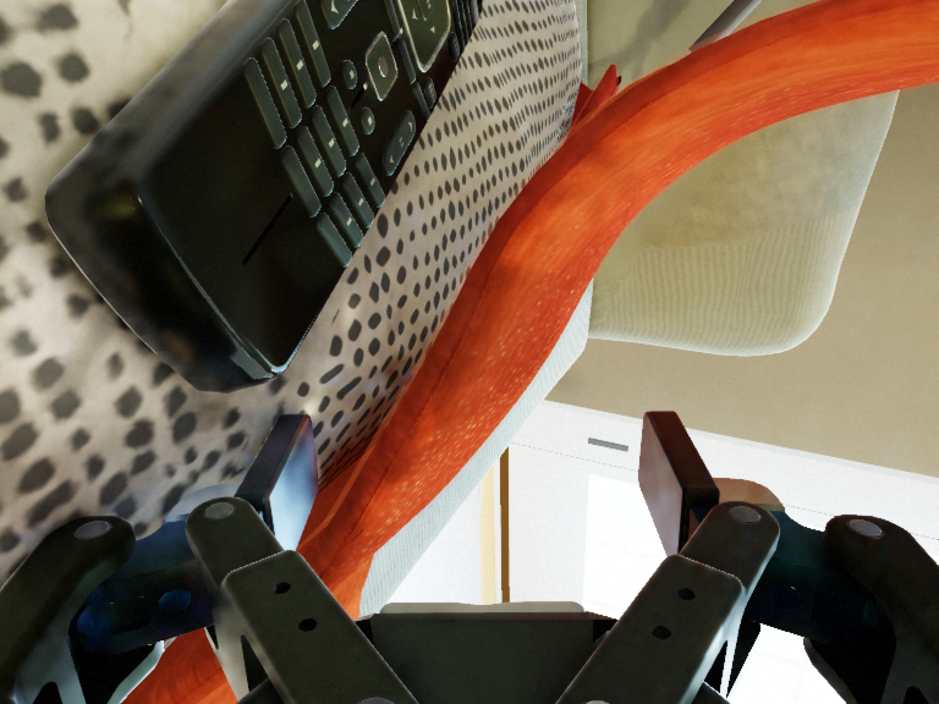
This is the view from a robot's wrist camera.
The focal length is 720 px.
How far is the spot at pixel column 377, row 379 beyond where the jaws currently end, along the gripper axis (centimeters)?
1.9 centimetres forward.
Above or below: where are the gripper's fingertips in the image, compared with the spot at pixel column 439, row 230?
In the image, the gripper's fingertips are below the spot at pixel column 439, row 230.
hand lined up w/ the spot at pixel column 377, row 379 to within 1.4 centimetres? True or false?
False.
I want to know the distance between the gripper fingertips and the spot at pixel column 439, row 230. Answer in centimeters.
The spot at pixel column 439, row 230 is 6.4 centimetres away.
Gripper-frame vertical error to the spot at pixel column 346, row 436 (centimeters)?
Go 0.9 centimetres down.
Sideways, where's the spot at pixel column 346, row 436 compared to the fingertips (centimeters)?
Looks like 3.6 centimetres left.
